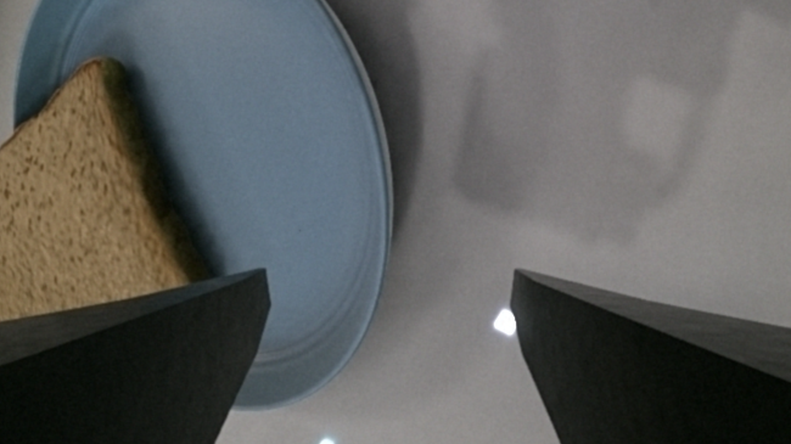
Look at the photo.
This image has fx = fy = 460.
Q1. Looking down the gripper's axis, how far ahead of the tips is the spot at (62, 6)?
A1. 91 millimeters.

Q2. How big is the sideways gap from the hand to the spot at (62, 6), and which way?
A2. Left 152 millimeters.

Q3. In the camera's picture, would you move the gripper up or down to point at the spot at (62, 6)?
A3. Up.

